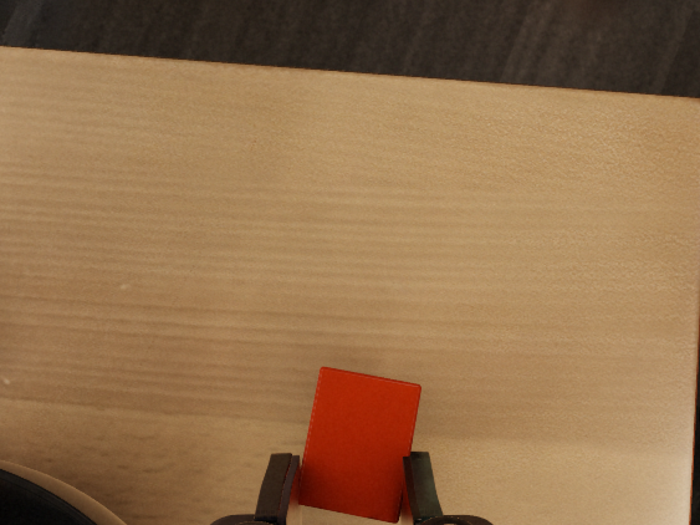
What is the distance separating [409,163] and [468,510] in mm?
119

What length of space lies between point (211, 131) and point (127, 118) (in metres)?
0.030

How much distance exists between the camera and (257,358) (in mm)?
263

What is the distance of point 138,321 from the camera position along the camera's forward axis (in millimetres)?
265

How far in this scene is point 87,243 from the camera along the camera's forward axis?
26.7 cm

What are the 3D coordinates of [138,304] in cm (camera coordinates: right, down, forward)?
(-7.3, 1.4, 26.5)

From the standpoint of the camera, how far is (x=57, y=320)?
10.44 inches

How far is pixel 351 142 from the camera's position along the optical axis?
0.268 metres

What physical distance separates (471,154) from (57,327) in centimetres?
15.5

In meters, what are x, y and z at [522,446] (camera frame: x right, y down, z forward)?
(0.058, 0.062, 0.260)

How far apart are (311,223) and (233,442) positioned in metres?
0.079

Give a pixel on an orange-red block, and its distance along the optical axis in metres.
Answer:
[341,457], 0.200 metres

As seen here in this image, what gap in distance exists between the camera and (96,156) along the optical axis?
269 mm

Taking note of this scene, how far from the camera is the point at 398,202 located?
266 mm

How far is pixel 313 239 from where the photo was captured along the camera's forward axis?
266 mm
